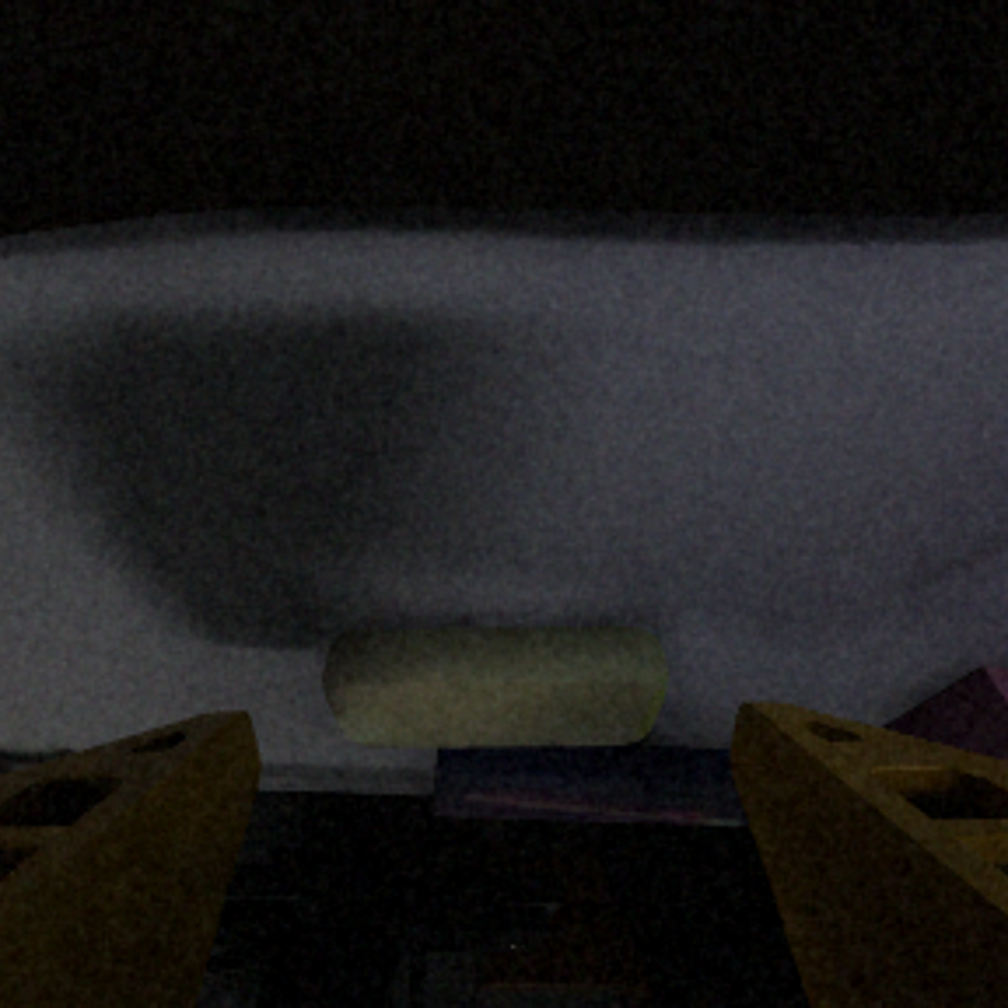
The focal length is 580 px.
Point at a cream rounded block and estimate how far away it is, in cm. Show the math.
Location: (404, 701)
Edge pixels: (325, 690), (668, 683)
Span in the image = sqrt((668 - 325)^2 + (690 - 683)^2) = 343 px
Actual span ≈ 5.7 cm
Depth = focal length * actual span / span in the image = 580 * 5.7 / 343 = 9.6 cm
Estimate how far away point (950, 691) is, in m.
0.118
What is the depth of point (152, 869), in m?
0.066
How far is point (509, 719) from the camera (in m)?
0.102
